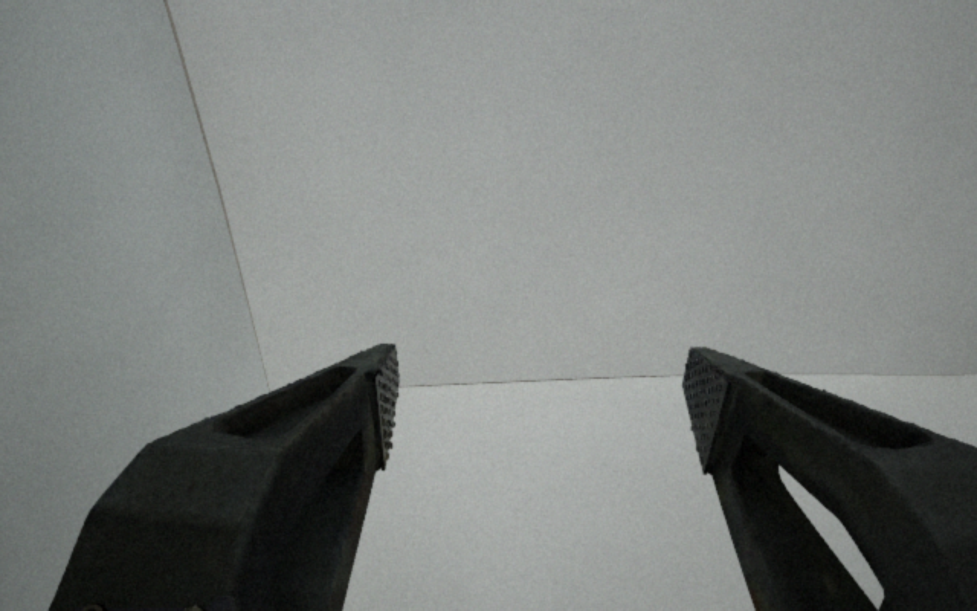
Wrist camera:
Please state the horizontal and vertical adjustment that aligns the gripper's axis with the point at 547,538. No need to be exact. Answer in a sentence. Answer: Go 3 cm right and 35 cm down.
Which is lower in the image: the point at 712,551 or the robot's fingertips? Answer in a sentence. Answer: The point at 712,551 is lower in the image.
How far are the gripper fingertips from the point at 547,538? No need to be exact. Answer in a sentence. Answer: I'd put it at 44 cm.
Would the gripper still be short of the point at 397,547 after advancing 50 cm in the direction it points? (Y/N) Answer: N
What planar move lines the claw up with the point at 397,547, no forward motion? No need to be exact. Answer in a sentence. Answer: Adjust 10 cm left and 35 cm down.
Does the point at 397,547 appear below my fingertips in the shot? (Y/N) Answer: Y.
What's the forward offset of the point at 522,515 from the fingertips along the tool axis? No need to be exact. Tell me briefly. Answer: 28 cm.
